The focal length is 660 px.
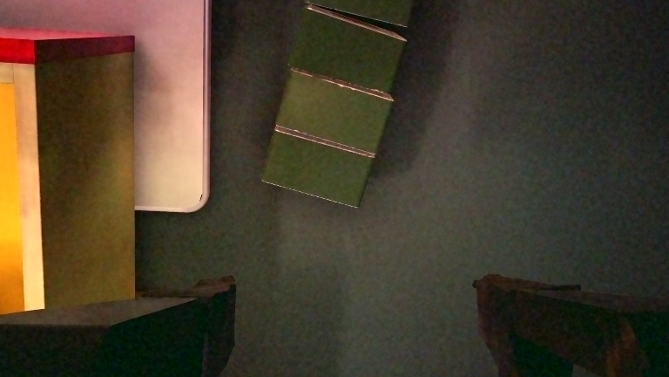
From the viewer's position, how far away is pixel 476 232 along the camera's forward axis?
28.3 centimetres

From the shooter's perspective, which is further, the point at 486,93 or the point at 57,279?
the point at 486,93

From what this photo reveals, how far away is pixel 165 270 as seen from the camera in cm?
28.7

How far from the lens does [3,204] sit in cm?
26.5

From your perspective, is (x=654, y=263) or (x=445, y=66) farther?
(x=654, y=263)

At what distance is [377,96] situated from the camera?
0.229m

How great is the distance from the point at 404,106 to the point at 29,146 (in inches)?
5.74

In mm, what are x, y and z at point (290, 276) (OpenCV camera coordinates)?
(-19, 38, 288)

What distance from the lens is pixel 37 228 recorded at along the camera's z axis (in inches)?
7.06

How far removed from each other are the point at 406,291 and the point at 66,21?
0.178 meters

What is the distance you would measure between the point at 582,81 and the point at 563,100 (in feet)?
0.034

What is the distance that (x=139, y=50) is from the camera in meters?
0.256

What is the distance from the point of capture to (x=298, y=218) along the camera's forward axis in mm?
281

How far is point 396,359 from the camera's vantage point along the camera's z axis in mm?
300

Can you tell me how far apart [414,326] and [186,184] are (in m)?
0.118

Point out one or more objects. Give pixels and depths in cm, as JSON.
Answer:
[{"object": "green block", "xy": [330, 58], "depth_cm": 22.6}]

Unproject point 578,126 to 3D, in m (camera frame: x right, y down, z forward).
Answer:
(0.101, -0.026, 0.271)

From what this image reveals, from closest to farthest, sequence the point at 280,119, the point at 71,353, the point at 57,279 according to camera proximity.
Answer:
the point at 71,353 → the point at 57,279 → the point at 280,119
